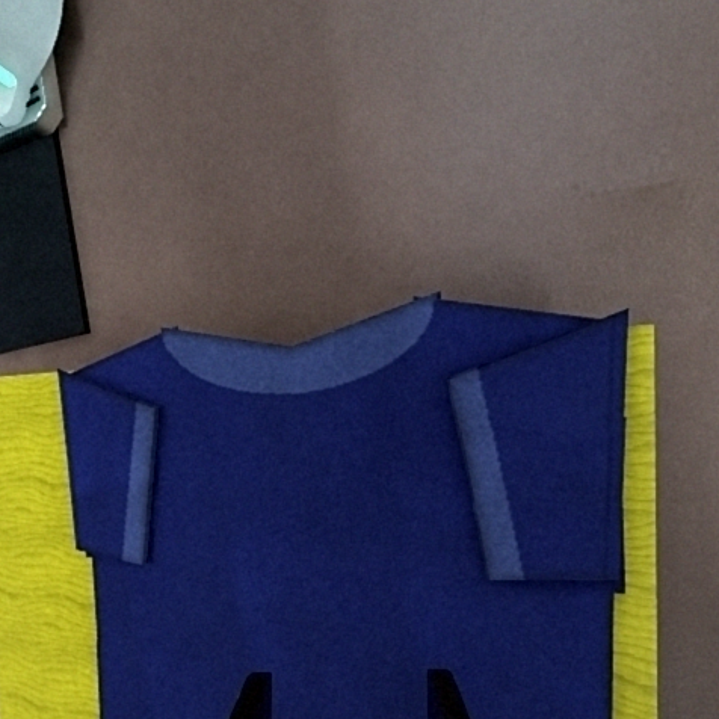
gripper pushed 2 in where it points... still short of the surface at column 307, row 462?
Yes

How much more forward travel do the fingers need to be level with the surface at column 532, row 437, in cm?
5.2 cm or so.

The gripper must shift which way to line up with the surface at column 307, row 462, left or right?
From what I can see, left.

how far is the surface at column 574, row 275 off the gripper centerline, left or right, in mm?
Probably 144 mm to the right.

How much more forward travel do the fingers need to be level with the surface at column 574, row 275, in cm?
It's 11.5 cm.

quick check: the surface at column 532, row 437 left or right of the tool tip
Pretty sure it's right.

